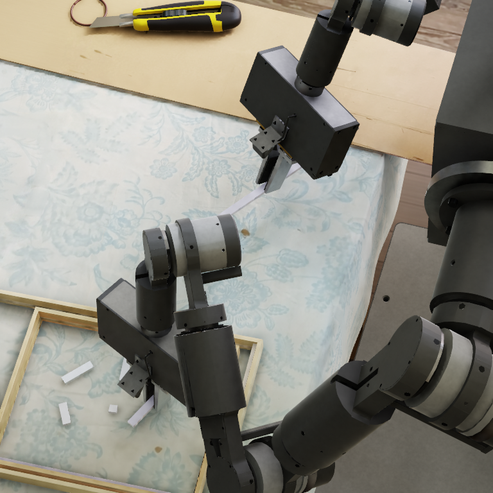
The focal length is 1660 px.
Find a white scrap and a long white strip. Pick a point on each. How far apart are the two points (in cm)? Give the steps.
White scrap: pixel (79, 373), depth ≈ 212.2 cm
Long white strip: pixel (250, 196), depth ≈ 216.1 cm
Gap across the image ≈ 31.5 cm
Depth gap = 216.1 − 212.2 = 3.9 cm
Distance = √(gap across the image² + depth gap²) = √(31.5² + 3.9²) = 31.7 cm
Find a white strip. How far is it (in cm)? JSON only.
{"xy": [148, 405], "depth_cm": 207.2}
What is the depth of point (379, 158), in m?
2.268
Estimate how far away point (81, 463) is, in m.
2.064
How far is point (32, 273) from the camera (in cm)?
220.7
